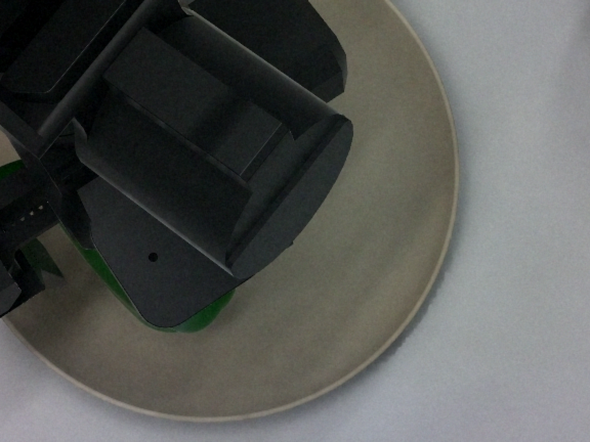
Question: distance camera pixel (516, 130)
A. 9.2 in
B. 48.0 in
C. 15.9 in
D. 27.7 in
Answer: D. 27.7 in

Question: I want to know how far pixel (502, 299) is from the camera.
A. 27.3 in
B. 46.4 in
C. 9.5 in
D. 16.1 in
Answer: A. 27.3 in

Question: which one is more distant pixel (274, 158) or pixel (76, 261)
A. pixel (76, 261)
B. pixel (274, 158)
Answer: A. pixel (76, 261)

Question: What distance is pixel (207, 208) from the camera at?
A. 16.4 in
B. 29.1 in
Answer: A. 16.4 in

